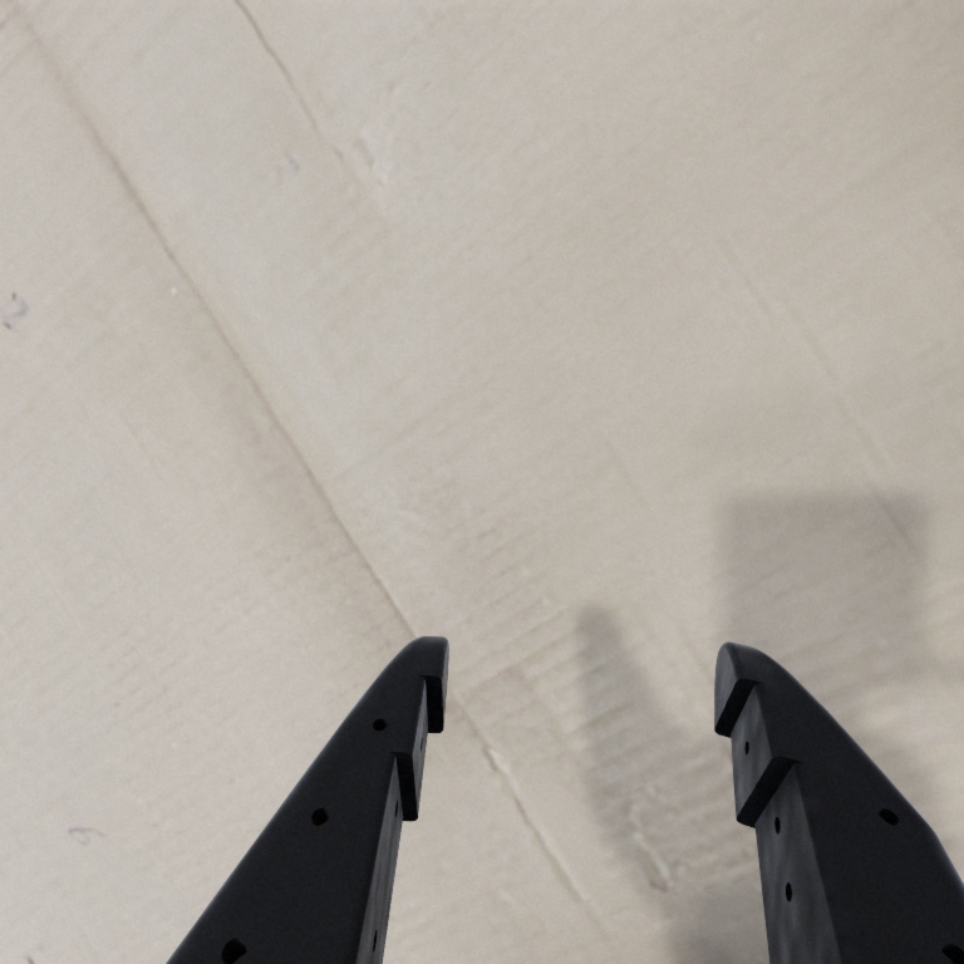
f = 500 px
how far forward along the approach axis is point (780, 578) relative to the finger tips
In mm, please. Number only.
48

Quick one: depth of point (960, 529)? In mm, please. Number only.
118

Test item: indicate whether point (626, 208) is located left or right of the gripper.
right

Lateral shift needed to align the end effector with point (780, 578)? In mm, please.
62 to the right

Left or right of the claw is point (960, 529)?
right

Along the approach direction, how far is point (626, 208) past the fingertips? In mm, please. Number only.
94

